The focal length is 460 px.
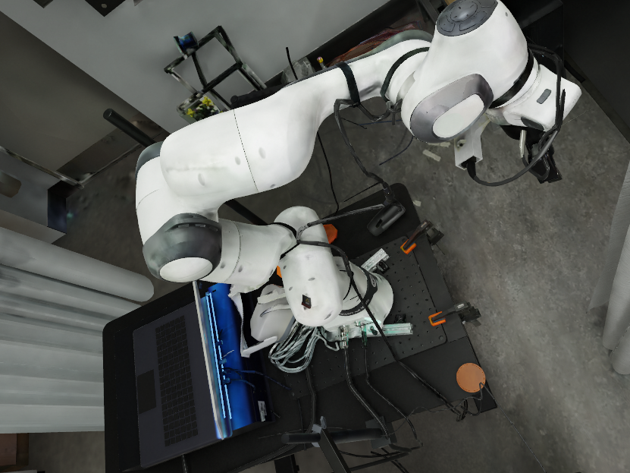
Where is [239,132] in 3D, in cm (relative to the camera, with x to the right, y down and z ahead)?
(-9.0, -12.4, 55.8)

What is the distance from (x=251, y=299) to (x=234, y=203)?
401 mm

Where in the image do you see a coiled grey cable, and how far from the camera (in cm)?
(308, 351), 124.8 cm

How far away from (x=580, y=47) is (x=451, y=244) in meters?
1.098

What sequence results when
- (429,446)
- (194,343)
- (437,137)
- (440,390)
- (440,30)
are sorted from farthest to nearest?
1. (429,446)
2. (194,343)
3. (440,390)
4. (437,137)
5. (440,30)

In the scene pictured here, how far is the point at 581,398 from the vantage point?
5.404 ft

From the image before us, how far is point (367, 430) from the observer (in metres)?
1.033

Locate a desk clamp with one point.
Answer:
(424, 228)

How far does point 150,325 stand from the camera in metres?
1.427

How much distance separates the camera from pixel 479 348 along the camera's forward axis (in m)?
1.869

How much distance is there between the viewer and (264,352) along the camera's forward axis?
135.0 cm

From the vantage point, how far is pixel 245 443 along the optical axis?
1280mm

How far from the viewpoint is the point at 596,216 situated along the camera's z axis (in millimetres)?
1829

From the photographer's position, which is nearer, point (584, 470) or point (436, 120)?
point (436, 120)

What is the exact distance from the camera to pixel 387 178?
2.349 metres

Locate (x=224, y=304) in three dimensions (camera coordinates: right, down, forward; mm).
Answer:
(-264, 198, 1360)

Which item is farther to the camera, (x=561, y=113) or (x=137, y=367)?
(x=137, y=367)

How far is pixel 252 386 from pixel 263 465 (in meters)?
1.145

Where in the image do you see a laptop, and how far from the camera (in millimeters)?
(171, 405), 1287 millimeters

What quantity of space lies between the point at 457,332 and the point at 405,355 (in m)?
0.138
